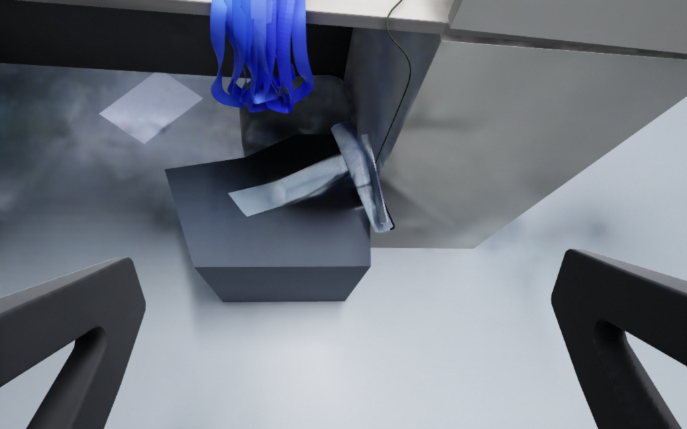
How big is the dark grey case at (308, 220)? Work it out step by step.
Actual span ≈ 34.2 cm
Endpoints: (189, 252), (384, 200)
Span in pixels = √((384 − 189)² + (252 − 200)²) = 202 px
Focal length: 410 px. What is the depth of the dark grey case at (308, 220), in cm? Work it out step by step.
Distance from the camera = focal length × actual span ÷ span in pixels = 410 × 34.2 ÷ 202 = 69.4 cm
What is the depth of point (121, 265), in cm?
8.1
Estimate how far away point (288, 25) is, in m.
0.392
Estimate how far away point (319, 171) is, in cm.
75.8
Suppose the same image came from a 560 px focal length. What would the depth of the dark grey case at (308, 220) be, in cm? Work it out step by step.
Distance from the camera = focal length × actual span ÷ span in pixels = 560 × 34.2 ÷ 202 = 94.8 cm
